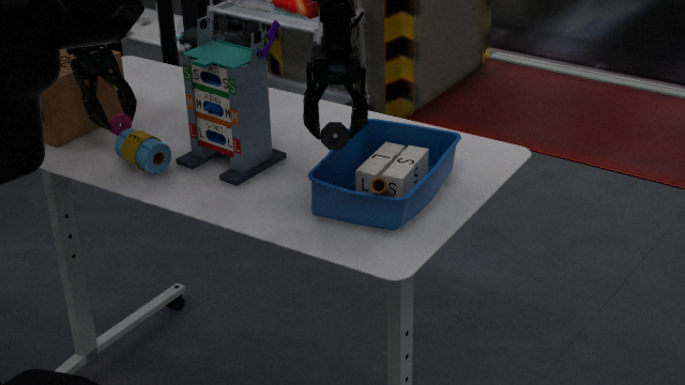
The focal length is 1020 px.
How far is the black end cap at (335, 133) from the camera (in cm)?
171.2
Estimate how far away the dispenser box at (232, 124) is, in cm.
210.7
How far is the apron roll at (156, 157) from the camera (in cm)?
219.0
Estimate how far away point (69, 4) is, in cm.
144.4
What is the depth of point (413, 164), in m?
2.00
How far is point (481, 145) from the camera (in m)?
2.23
